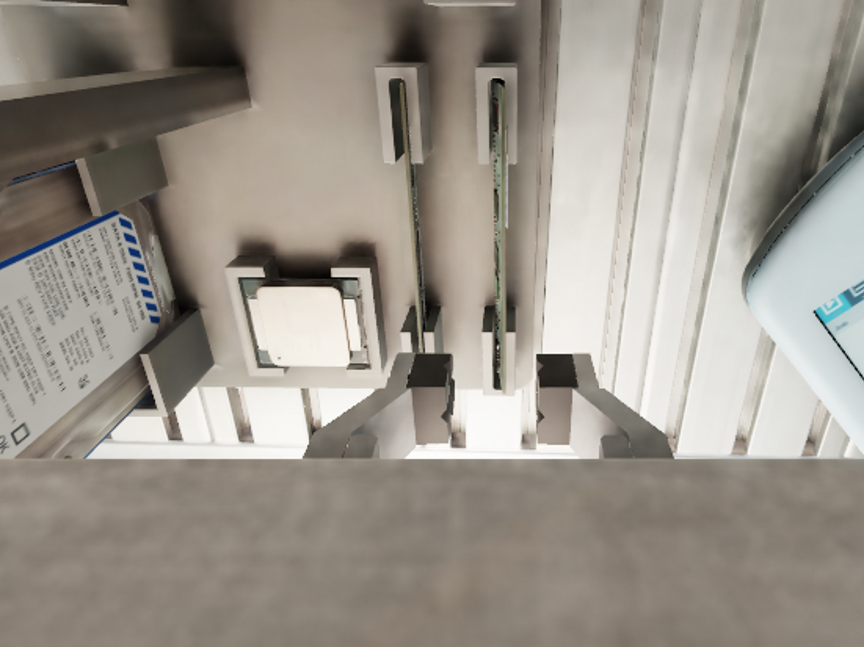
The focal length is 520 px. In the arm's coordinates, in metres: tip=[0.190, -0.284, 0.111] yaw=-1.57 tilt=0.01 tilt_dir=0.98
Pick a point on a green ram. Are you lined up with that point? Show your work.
Green ram: pixel (502, 174)
Where the gripper would land: (501, 261)
Error right in the picture ≈ 0.001 m
Error up in the picture ≈ 0.037 m
Picture right, in the arm's axes = (cos(yaw), sin(yaw)) = (cos(-1.57), sin(-1.57)) = (0.001, -1.000)
Picture up, in the arm's axes = (-sin(yaw), cos(yaw)) = (1.000, 0.001)
Move = error right × picture right + error up × picture up = 0.001 × (0.001, -1.000) + 0.037 × (1.000, 0.001) = (0.037, -0.001) m
New position = tip + move = (0.190, -0.284) + (0.037, -0.001) = (0.227, -0.285) m
Length of the move = √(0.037² + (-0.001)²) = 0.037 m
Lined up (within 0.02 m)? 0.037 ≥ 0.02, so no
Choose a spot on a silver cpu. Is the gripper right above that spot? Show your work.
Silver cpu: pixel (298, 340)
Where the gripper would land: (501, 261)
Error right in the picture ≈ -0.095 m
Error up in the picture ≈ -0.046 m
Picture right, in the arm's axes = (cos(yaw), sin(yaw)) = (cos(-1.57), sin(-1.57)) = (0.001, -1.000)
Picture up, in the arm's axes = (-sin(yaw), cos(yaw)) = (1.000, 0.001)
Move = error right × picture right + error up × picture up = -0.095 × (0.001, -1.000) + (-0.046) × (1.000, 0.001) = (-0.046, 0.095) m
New position = tip + move = (0.190, -0.284) + (-0.046, 0.095) = (0.144, -0.189) m
Length of the move = √((-0.046)² + 0.095²) = 0.106 m
Lined up (within 0.02 m)? 0.106 ≥ 0.02, so no
